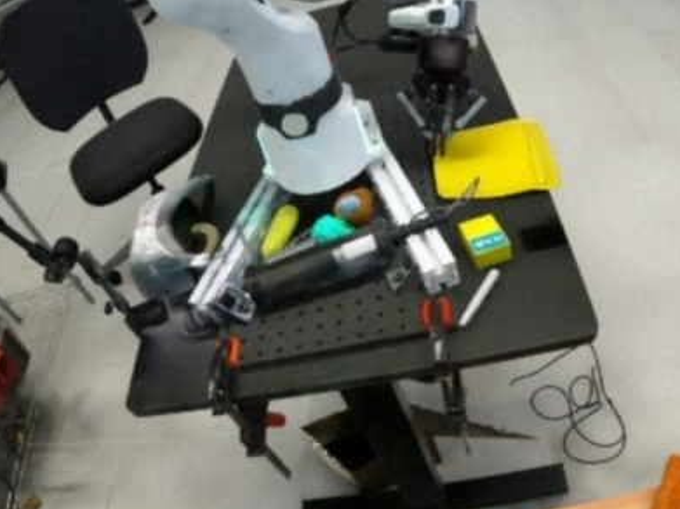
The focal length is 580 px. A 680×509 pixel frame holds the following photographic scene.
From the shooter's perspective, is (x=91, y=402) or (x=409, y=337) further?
(x=91, y=402)

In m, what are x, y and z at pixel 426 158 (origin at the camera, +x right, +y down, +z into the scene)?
(0.134, -0.150, 0.885)

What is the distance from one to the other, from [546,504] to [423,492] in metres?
0.291

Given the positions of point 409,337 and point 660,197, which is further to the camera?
point 660,197

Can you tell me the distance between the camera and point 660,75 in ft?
6.807

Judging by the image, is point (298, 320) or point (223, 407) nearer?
point (223, 407)

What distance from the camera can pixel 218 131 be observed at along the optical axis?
1.151 m

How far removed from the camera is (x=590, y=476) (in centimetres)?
112.7

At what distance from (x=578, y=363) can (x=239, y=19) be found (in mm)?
1147

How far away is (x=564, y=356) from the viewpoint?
4.459 ft

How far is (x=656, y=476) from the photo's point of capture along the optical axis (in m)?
1.070

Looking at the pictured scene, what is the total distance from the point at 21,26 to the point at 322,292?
160.3 cm

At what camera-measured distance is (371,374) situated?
0.640m

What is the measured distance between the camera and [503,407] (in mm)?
1319

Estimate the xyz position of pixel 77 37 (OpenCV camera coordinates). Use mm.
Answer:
(-918, -744, 1758)

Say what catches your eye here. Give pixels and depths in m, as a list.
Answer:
- grey curved shell (159, 270): 0.759 m

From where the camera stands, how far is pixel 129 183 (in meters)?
1.633

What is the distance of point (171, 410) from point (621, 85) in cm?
213.7
